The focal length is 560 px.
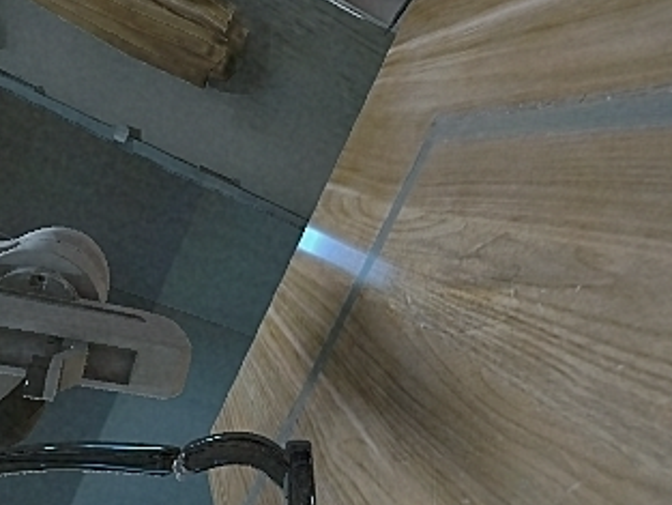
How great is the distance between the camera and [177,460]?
0.222 feet

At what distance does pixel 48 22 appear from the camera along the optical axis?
162.6 centimetres

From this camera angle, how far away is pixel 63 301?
1.132ft

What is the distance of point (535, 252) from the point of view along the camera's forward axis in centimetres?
34.3

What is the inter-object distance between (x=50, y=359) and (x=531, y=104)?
34.7 centimetres

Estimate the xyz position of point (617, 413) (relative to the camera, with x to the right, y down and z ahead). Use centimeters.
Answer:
(11.9, 7.3, 25.1)

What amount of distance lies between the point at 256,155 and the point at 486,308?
5.296 ft

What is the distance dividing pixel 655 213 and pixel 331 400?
28.5 centimetres

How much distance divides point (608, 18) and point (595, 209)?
0.450ft

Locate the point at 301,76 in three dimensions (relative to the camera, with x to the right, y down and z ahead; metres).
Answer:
(-0.138, -0.545, 1.899)

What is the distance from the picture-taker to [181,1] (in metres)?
1.64

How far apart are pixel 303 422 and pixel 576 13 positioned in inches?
14.75

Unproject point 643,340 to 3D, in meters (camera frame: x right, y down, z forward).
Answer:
(0.130, 0.042, 0.259)

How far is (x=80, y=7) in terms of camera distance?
60.77 inches

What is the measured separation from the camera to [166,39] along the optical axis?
5.363 feet

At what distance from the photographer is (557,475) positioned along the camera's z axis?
260 mm

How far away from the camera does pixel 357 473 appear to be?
39.4cm
